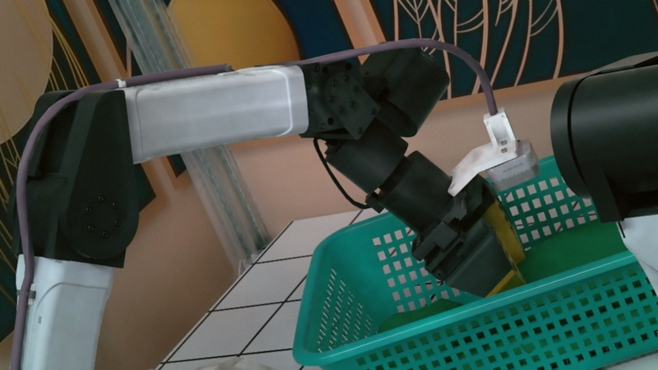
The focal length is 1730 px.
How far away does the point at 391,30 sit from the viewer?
185.4 centimetres

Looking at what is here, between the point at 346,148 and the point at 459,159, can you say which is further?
the point at 459,159

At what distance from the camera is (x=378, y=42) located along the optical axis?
1.870 metres

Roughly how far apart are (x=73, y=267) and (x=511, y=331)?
14.69 inches

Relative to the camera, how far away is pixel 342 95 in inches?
55.86

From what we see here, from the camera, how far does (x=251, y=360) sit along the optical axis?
1.741 metres

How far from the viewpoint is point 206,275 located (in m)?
2.035

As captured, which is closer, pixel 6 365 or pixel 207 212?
pixel 6 365

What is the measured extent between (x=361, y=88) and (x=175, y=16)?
0.596 m

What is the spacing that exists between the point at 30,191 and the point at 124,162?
0.081 m

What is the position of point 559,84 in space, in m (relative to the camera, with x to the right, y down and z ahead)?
(0.239, -0.105, 1.793)

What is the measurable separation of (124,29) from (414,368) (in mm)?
700

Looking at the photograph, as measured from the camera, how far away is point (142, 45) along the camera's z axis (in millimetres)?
1979

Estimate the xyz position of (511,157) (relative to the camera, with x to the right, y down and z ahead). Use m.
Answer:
(0.153, -0.023, 1.448)

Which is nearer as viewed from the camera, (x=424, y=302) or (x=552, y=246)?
(x=552, y=246)

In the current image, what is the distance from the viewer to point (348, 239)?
64.98 inches

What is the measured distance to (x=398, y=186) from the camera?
1466mm
